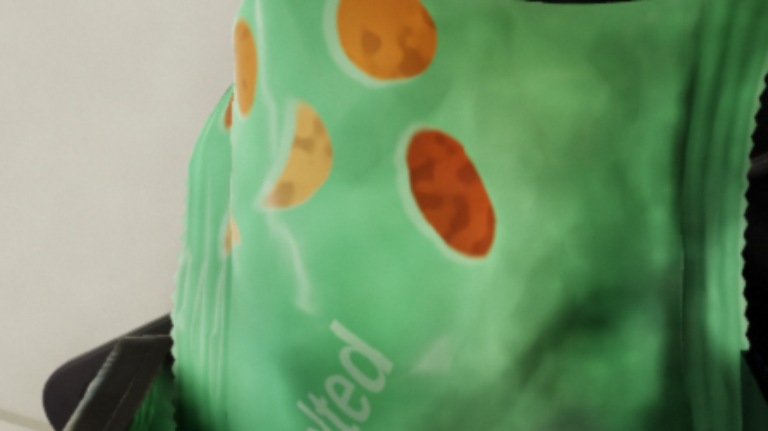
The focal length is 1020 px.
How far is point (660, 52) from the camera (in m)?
0.11
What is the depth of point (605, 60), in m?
0.11
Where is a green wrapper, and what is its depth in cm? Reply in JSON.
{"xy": [471, 227], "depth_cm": 10.2}
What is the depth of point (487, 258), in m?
0.10
